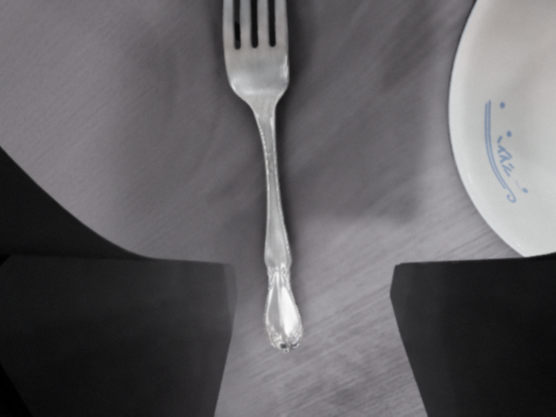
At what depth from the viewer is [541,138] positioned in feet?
0.411

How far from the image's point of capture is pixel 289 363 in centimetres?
21.2

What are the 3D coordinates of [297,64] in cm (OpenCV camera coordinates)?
(0.8, -5.7, 16.9)

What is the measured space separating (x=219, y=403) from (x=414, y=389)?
10.2 centimetres

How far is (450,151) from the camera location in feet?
0.545

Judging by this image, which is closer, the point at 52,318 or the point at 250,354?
the point at 52,318

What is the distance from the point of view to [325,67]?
167 mm

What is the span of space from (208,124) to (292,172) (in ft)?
0.135

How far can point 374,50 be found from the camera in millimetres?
161

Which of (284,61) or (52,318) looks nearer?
(52,318)

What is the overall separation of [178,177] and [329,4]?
9.6 centimetres

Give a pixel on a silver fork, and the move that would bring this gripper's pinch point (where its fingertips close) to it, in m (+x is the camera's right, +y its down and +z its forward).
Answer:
(253, 85), offset (-0.019, -0.065, 0.043)

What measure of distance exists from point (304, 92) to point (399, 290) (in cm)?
9.4

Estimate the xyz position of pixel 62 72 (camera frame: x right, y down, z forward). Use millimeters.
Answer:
(-95, -60, 191)

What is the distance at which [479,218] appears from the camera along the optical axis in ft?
0.562

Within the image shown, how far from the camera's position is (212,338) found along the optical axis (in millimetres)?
88

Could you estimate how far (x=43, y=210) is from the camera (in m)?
0.033

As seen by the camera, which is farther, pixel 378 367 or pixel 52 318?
pixel 378 367
